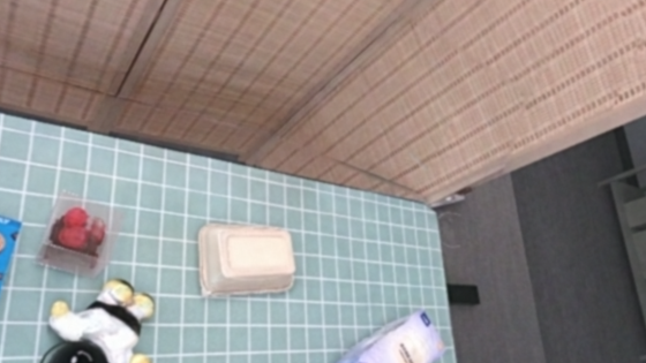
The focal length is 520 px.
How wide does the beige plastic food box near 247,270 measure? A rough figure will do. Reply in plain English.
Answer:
16 centimetres, roughly.
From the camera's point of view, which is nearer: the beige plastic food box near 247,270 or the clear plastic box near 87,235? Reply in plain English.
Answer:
The clear plastic box is closest.
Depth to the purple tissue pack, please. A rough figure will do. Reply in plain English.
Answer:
Looks like 98 centimetres.
